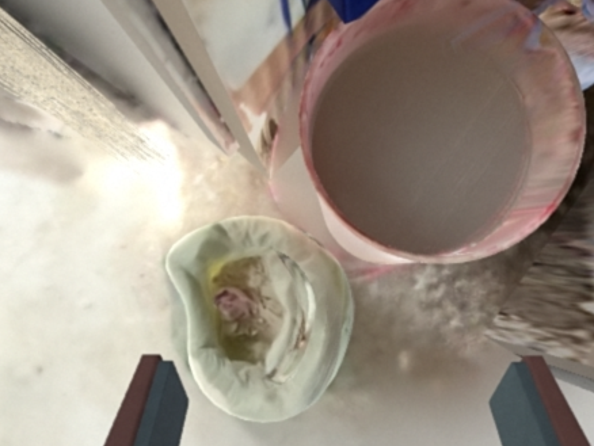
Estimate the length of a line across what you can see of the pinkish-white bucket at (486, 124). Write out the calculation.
Real span ~ 30.0 cm
Edge pixels: (298, 122), (585, 122)
Apparent span = 585 - 298 = 287 px
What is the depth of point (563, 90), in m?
0.461
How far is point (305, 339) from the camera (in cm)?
59.0
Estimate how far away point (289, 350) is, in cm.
58.7
